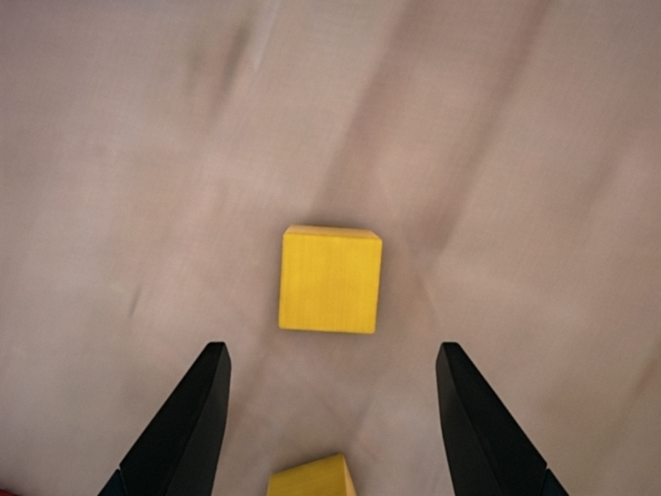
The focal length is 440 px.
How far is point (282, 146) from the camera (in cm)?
15.7
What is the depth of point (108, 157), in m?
0.156
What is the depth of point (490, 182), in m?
0.161
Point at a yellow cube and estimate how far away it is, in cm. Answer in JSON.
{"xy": [313, 269], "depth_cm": 13.4}
